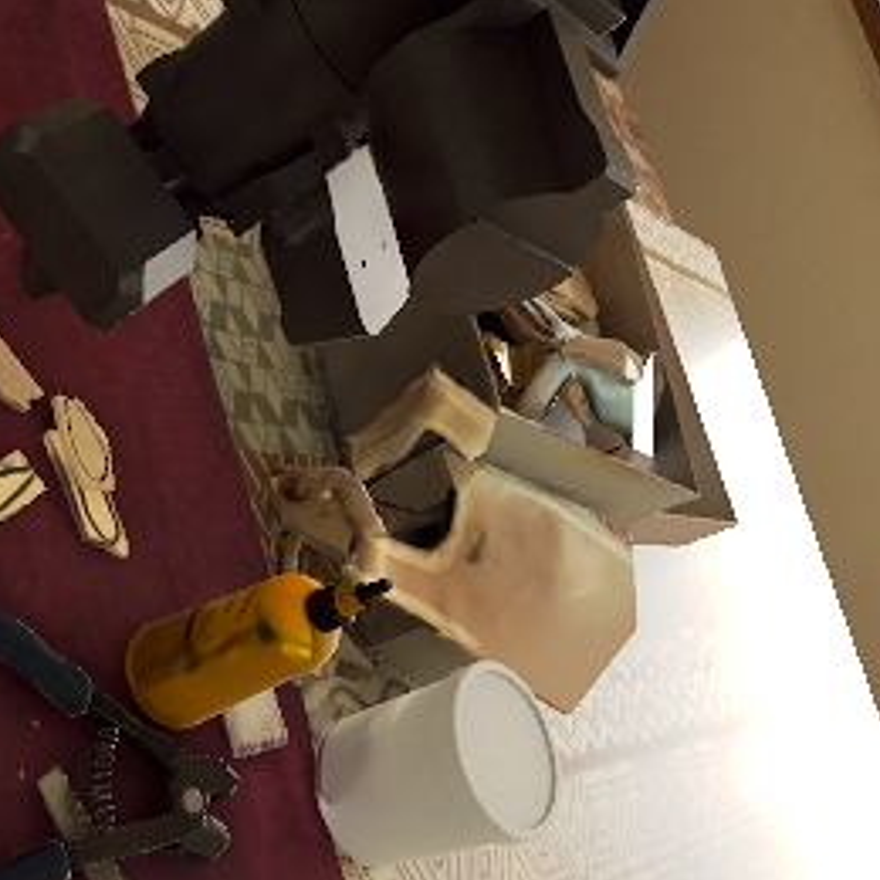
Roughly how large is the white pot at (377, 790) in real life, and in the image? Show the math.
Physical size ≈ 11.8 cm
Edges: (318, 797), (554, 738)
Size in the image = √((554 − 318)² + (797 − 738)²) = 243 px
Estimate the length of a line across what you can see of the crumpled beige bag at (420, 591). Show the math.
Physical size ≈ 13.6 cm
Edges: (366, 653), (521, 478)
Size in the image = √((521 − 366)² + (653 − 478)²) = 234 px
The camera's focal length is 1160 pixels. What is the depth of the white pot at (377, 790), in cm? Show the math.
Depth = focal length × physical size / size in the image = 1160 × 11.8 / 243 = 56.3 cm
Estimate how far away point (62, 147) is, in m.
0.33
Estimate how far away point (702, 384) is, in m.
1.21
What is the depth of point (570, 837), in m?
0.72
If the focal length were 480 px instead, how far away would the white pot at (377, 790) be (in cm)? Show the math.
Depth = focal length × physical size / size in the image = 480 × 11.8 / 243 = 23.3 cm
